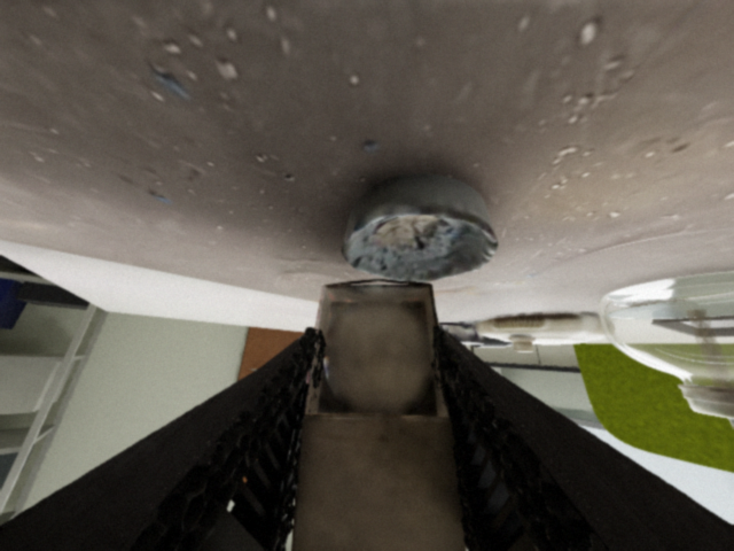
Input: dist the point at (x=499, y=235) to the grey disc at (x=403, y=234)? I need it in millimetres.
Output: 37 mm.
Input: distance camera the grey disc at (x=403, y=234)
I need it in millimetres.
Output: 84 mm.
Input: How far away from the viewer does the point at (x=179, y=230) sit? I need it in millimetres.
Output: 92 mm.
